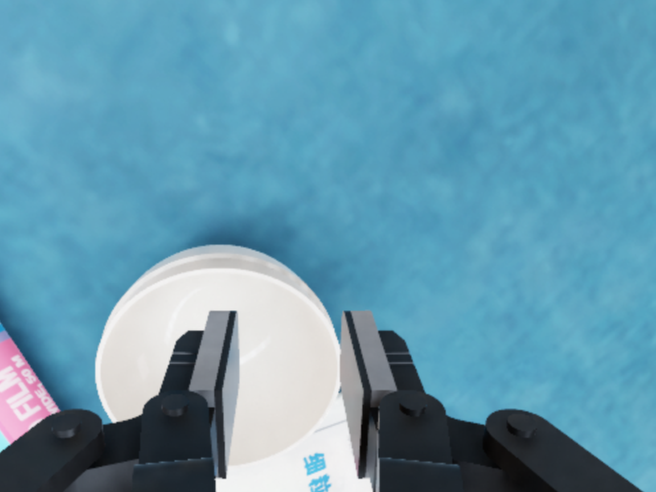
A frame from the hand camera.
[request] What's the distance from my viewpoint to the beige bowl located at [203, 254]? Give it in m.
[reply] 0.300 metres.
[request] please estimate depth for pixel [491, 478]
Give it in m.
[reply] 0.113 metres.
[request] Which has more distance from the camera: pixel [162, 335] or pixel [77, 446]?
[reply] Pixel [162, 335].
[request] Taking depth into account, what's the distance between pixel [5, 361] and the beige bowl located at [203, 254]? Give it in m.
[reply] 0.131 metres.
[request] Which is farther away in this picture, pixel [5, 361] or pixel [531, 478]?
[reply] Pixel [5, 361].
[request] What distance separates pixel [123, 364] from the camera? Give it in m.
[reply] 0.329 metres.
[request] From the camera, how far is pixel [269, 339]? Give it in m.
[reply] 0.368 metres.
[request] Pixel [123, 364] to pixel [531, 478], how far? Give it in m.
[reply] 0.265 metres.
